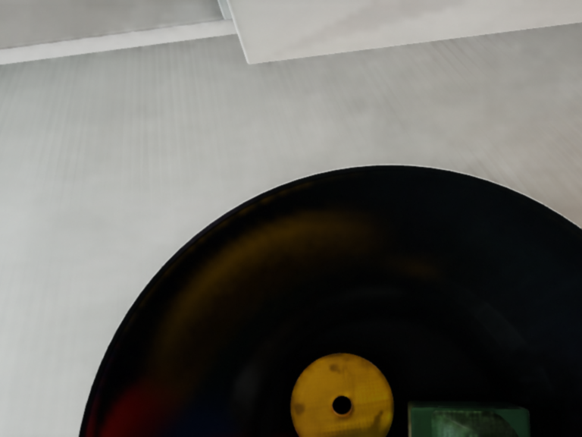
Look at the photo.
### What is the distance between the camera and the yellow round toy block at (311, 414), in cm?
22 centimeters.

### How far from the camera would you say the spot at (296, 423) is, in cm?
22 centimeters.

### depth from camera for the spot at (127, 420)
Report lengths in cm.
20 centimeters.

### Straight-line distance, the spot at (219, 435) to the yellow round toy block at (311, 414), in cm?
3 centimeters.

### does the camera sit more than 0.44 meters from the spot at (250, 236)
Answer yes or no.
No.

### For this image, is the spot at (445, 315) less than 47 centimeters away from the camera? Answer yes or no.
Yes.

